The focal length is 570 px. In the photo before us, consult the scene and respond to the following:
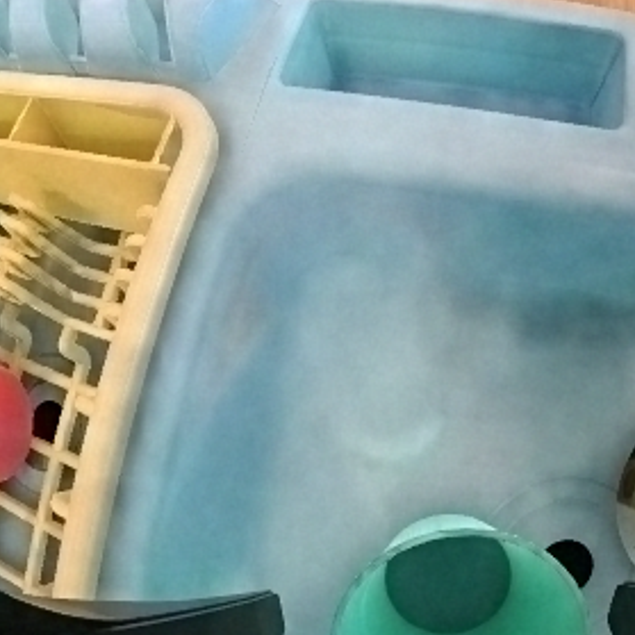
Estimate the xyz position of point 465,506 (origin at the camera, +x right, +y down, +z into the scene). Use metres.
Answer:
(0.042, 0.058, 0.162)

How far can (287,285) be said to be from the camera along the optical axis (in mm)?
171

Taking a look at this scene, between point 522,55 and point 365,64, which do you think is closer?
point 522,55

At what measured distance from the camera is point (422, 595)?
0.512 ft

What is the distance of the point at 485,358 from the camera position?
6.74 inches

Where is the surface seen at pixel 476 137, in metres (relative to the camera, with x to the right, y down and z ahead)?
(0.038, -0.043, 0.130)

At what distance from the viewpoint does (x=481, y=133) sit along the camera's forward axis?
0.130 metres

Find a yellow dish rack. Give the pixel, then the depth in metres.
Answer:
[48, 133], 0.163 metres

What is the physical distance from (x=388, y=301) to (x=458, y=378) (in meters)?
0.033

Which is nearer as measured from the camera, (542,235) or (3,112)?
(542,235)

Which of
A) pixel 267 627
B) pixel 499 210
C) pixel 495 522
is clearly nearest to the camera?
pixel 267 627

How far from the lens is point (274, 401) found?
17.2 centimetres

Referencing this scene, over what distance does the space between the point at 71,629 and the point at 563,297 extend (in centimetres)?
15.7

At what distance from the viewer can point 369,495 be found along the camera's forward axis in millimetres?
168

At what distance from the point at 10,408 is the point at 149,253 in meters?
0.090

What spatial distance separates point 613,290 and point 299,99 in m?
0.106

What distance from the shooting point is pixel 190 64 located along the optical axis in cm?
14.3

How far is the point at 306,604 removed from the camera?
0.163 m
